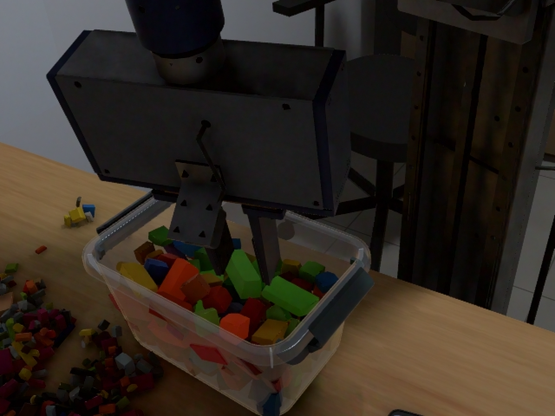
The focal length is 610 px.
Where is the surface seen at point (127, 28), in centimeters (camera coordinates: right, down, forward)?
(-37.0, -44.4, 151.2)

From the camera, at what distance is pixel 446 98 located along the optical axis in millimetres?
697

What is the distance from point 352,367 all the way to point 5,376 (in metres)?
0.34

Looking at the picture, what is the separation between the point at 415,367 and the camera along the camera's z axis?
0.62 metres

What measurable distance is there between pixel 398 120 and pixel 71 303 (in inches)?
41.81

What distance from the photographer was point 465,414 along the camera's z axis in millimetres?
570

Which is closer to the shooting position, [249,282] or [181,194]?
[181,194]

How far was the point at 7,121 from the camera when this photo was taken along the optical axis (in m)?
1.28

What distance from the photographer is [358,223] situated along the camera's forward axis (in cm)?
200.5

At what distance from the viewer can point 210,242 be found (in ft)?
1.13

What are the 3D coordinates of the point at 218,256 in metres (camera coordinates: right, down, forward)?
(-0.042, 0.034, 0.437)

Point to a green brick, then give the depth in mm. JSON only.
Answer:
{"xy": [283, 289], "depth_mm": 581}

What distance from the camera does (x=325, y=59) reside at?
304 millimetres

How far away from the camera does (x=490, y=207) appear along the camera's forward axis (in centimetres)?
71.5

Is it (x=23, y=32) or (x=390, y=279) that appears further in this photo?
(x=23, y=32)

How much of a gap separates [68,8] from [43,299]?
84.1 cm

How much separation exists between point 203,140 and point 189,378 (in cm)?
36.5

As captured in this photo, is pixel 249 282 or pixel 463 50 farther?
pixel 463 50
